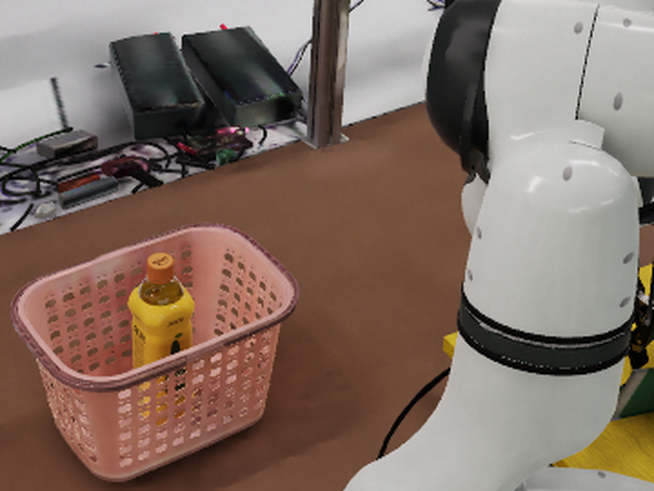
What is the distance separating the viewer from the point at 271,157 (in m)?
2.01

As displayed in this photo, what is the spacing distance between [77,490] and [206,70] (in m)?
0.87

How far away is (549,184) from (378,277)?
0.99m

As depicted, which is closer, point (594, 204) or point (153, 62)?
point (594, 204)

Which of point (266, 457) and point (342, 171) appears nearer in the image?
point (266, 457)

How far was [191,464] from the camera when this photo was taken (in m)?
1.50

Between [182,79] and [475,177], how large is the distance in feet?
3.10

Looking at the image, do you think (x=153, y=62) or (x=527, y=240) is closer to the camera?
(x=527, y=240)

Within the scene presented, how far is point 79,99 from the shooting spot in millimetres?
2128

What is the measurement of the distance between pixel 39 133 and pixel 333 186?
0.46 metres

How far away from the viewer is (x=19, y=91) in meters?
2.14

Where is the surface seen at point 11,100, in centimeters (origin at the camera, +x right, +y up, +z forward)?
(-49.8, 22.8, 211.3)

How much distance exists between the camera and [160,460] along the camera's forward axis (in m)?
1.48

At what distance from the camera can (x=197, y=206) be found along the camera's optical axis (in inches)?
74.78

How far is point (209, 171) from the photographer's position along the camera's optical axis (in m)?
1.97

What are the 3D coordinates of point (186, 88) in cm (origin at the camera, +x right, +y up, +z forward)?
(-21.7, 24.2, 206.3)

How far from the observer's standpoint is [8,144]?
2.01 m
